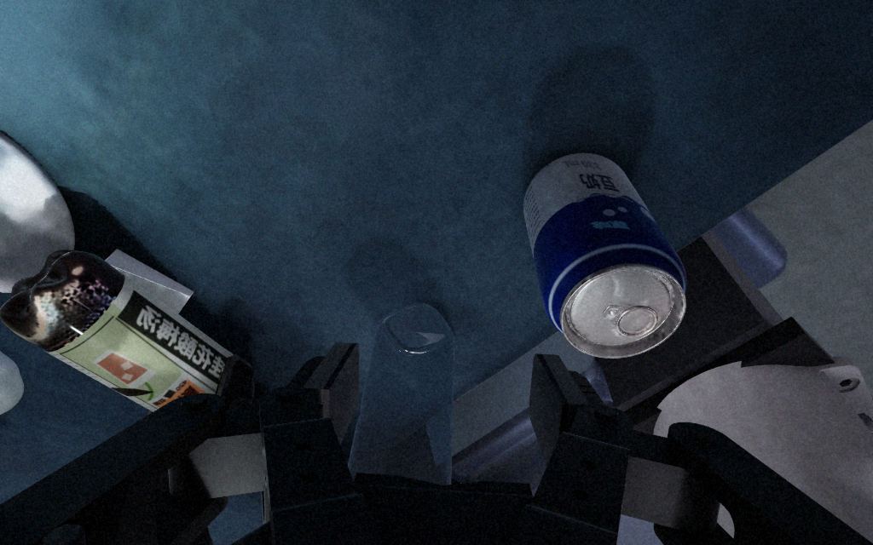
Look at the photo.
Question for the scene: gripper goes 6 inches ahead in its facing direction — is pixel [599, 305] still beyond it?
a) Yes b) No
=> b) No
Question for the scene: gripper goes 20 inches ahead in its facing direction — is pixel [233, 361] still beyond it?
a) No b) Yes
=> a) No
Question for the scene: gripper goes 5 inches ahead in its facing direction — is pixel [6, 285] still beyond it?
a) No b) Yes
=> b) Yes
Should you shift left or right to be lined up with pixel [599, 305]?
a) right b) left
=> a) right
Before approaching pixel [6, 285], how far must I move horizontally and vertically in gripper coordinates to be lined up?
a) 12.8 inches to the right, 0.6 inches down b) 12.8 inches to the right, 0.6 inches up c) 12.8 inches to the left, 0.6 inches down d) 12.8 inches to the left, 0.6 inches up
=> c) 12.8 inches to the left, 0.6 inches down
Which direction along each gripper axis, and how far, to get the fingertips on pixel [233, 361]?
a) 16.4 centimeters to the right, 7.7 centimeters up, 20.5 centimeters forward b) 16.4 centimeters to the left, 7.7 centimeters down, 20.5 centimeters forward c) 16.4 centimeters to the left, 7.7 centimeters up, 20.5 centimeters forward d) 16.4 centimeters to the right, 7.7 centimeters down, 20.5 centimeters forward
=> b) 16.4 centimeters to the left, 7.7 centimeters down, 20.5 centimeters forward
